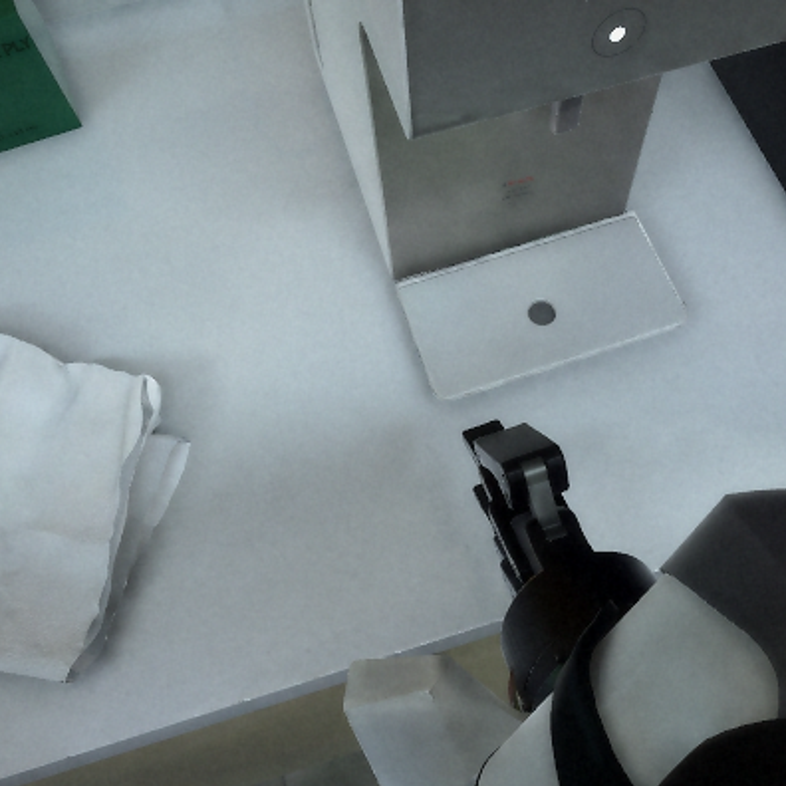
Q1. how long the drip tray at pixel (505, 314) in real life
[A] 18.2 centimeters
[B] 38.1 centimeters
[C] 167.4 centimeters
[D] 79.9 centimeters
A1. [A]

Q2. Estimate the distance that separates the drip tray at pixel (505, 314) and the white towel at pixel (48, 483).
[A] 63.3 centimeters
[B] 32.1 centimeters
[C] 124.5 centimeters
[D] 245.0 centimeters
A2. [B]

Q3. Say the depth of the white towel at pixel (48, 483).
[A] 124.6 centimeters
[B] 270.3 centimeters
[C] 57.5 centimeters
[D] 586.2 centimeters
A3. [C]

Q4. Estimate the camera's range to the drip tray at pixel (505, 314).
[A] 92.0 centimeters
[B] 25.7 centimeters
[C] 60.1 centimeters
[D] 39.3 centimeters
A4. [C]

